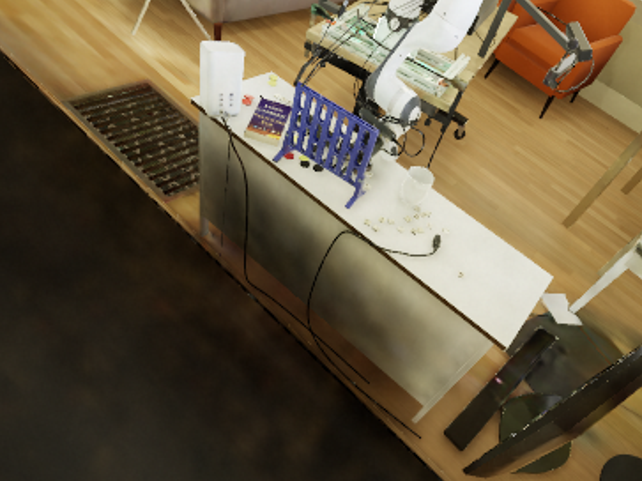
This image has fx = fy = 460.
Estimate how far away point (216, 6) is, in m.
2.634
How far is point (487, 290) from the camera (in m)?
1.293
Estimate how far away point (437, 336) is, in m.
1.337
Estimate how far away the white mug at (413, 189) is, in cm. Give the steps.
Real size: about 12.4 cm
Opposite edges: (406, 204), (425, 168)
Size in pixels = sqrt((425 - 406)^2 + (204 - 168)^2) = 41 px
Distance from the camera = focal length * real size / size in pixels = 460 * 12.4 / 41 = 139.1 cm
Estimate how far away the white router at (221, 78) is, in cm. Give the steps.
Real size: about 12.2 cm
Opposite edges: (199, 78), (241, 78)
Size in pixels = 241 - 199 = 42 px
Distance from the camera = focal length * real size / size in pixels = 460 * 12.2 / 42 = 133.6 cm
